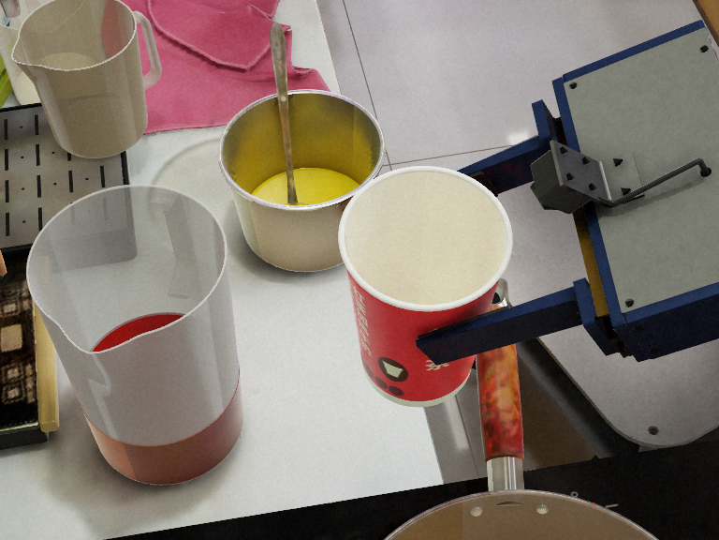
The red paper cup at <430, 217> is at a depth of 71 cm.
The small ladle at <281, 67> has a depth from the camera of 109 cm.
Out of the translucent jug at <79, 53> and the spot at <638, 72>, the one further from the camera is the translucent jug at <79, 53>.
In this image, the depth of the spot at <141, 478> is roughly 96 cm.
Along the camera's viewing axis, the spot at <163, 457> is 93 cm out.
The estimated distance from the translucent jug at <79, 53> to the spot at <302, 317> is 32 cm.
